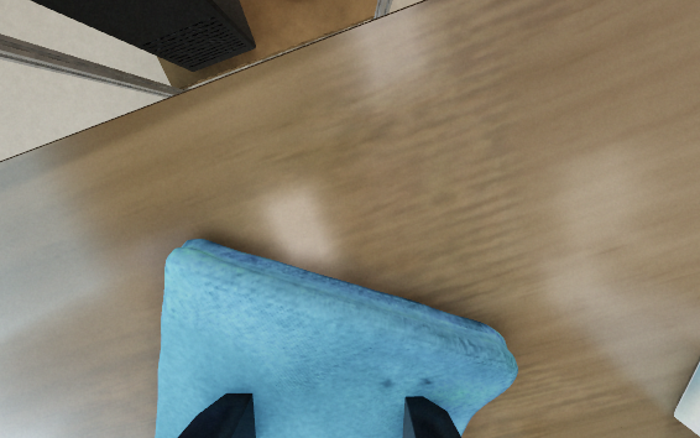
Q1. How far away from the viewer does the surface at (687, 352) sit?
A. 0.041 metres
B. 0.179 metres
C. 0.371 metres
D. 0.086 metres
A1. D

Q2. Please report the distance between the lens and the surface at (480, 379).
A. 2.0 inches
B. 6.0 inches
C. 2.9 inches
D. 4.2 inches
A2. C

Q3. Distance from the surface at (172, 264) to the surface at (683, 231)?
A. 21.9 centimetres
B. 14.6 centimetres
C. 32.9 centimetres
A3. B

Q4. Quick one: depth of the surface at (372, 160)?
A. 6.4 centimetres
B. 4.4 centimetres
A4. A

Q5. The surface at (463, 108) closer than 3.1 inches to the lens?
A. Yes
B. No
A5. A

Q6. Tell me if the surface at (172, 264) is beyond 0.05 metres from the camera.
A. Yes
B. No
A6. A

